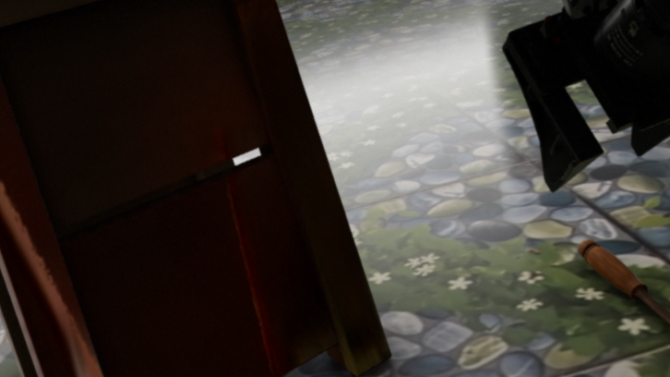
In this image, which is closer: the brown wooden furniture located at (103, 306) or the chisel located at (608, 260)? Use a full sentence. The brown wooden furniture located at (103, 306) and the chisel located at (608, 260) differ in depth, and the closer of them is the brown wooden furniture.
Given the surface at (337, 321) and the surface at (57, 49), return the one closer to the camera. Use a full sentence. Depth-wise, of the surface at (337, 321) and the surface at (57, 49), the nearer is the surface at (57, 49).
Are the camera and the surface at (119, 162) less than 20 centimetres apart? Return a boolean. False
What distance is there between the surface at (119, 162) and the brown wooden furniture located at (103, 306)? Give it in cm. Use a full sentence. The distance of the surface at (119, 162) from the brown wooden furniture located at (103, 306) is about 9.7 centimetres.
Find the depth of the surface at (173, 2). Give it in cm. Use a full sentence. The distance between the lens and the surface at (173, 2) is 46.6 centimetres.
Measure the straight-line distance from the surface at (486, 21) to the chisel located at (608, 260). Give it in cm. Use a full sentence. The estimated distance from the chisel located at (608, 260) to the surface at (486, 21) is 113.9 centimetres.
